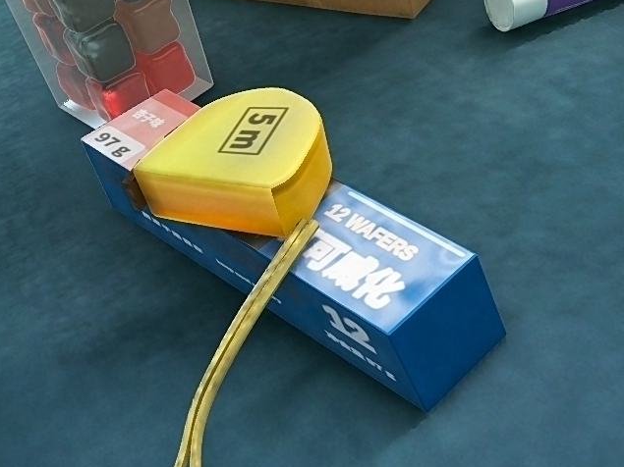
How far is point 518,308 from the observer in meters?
0.340

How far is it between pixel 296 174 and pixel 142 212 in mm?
123

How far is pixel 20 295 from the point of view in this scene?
406mm

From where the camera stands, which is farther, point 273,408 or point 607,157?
point 607,157

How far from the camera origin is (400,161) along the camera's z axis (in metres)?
0.424

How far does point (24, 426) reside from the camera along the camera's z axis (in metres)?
0.348

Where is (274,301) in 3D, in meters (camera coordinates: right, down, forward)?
(-0.016, 0.030, 0.353)

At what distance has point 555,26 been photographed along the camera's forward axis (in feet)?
1.597

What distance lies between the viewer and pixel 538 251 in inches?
14.19

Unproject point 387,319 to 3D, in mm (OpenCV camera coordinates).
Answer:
(28, 32, 291)

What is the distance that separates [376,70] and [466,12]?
0.270 feet

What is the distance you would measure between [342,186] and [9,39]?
14.83 inches

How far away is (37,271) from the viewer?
0.416 meters

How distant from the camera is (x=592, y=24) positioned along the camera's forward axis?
1.581 ft

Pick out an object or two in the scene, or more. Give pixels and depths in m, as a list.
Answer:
- biscuit box (398, 307): 0.294 m
- yellow tape measure (214, 180): 0.320 m
- clear plastic box (104, 11): 0.438 m

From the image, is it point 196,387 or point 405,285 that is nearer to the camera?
point 405,285

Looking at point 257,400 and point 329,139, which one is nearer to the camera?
point 257,400

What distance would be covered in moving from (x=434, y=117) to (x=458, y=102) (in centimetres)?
1.8
